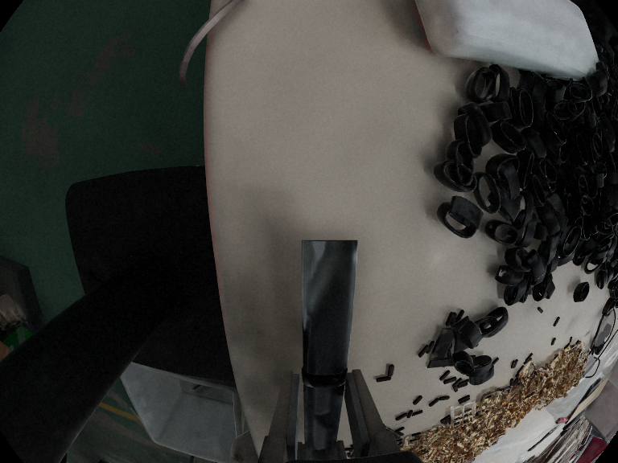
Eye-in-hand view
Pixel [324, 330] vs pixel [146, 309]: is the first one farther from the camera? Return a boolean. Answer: false
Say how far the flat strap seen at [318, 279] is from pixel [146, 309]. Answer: 47.0 cm
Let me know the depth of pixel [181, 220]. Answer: 48.7 cm
